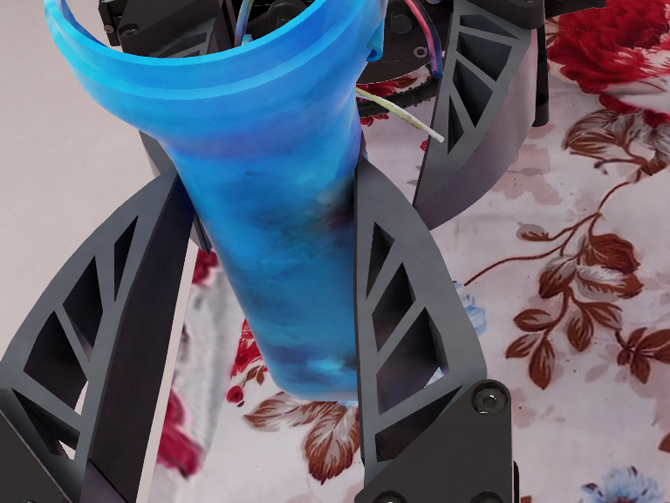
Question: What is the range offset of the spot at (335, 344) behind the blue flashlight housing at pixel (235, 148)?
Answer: 77 millimeters.

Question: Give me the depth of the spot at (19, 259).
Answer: 1654 millimeters.

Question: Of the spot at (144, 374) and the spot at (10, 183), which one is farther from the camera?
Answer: The spot at (10, 183).

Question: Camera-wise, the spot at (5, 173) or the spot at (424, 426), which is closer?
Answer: The spot at (424, 426).

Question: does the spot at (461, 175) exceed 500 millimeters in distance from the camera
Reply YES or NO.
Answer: NO.

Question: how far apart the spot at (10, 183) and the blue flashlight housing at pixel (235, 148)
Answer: 1601 millimeters.

